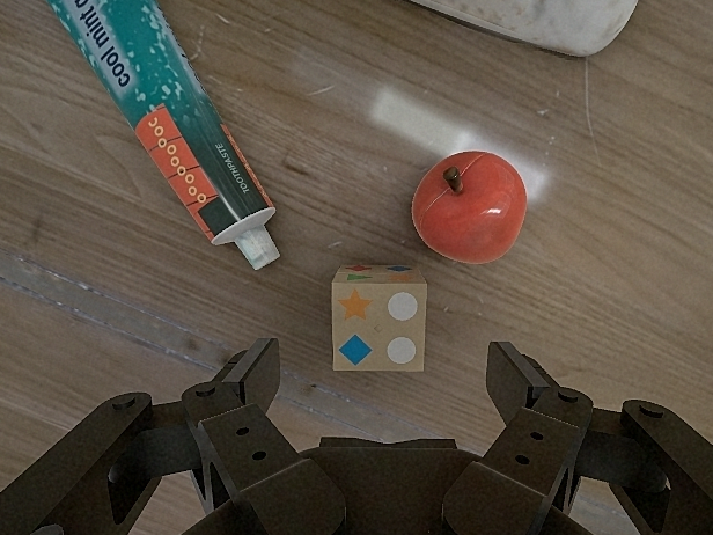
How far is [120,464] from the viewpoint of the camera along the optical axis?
0.301ft

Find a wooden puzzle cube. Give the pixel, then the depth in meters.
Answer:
(372,339), 0.187 meters

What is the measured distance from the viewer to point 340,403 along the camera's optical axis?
249 millimetres

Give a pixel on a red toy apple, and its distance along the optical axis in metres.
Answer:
[491, 202], 0.161 metres

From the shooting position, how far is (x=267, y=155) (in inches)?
8.64

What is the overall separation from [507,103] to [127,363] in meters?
0.293

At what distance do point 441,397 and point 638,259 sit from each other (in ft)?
0.505

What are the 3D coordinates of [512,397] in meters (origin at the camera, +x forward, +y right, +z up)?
(0.114, 0.051, -0.043)

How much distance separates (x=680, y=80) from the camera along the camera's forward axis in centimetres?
19.8

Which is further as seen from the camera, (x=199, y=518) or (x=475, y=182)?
(x=199, y=518)

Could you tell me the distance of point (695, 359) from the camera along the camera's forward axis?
22.8 centimetres

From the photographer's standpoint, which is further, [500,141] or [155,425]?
[500,141]

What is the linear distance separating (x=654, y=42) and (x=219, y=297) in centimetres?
29.5

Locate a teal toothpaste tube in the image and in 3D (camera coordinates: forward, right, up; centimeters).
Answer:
(174, 129), at (18.4, -8.8, 6.7)

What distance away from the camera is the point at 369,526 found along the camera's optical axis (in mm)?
59

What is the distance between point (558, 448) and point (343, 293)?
0.126 metres

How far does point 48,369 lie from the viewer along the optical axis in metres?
0.256

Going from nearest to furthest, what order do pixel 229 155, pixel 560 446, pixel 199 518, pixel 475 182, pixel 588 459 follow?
pixel 560 446
pixel 588 459
pixel 475 182
pixel 229 155
pixel 199 518

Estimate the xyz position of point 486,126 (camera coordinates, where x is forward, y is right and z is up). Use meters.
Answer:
(0.209, 0.077, 0.081)

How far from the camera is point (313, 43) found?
0.206 meters
